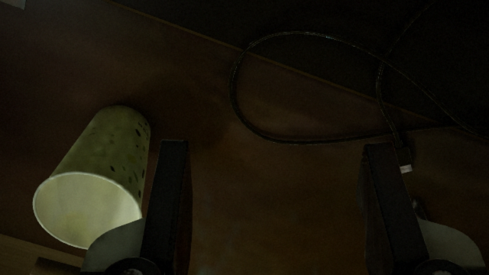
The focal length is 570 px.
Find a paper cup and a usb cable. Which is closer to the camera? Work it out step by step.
Paper cup: pixel (112, 167), depth ≈ 44.8 cm
Usb cable: pixel (403, 151), depth ≈ 52.8 cm
Compare the depths: 44.8 < 52.8
Answer: paper cup
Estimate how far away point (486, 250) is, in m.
0.615
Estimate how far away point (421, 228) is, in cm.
12.2
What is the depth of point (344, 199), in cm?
58.5
